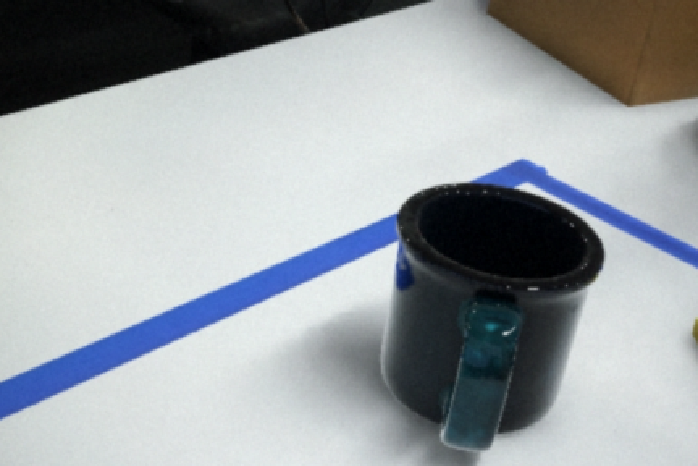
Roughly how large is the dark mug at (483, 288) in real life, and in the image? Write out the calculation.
Actual size ≈ 13.1 cm
Edge pixels: (437, 423), (517, 189)
Apparent size = √((517 - 437)² + (423 - 189)²) = 247 px
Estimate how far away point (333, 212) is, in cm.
86.1
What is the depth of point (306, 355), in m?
0.724
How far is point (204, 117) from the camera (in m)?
0.944
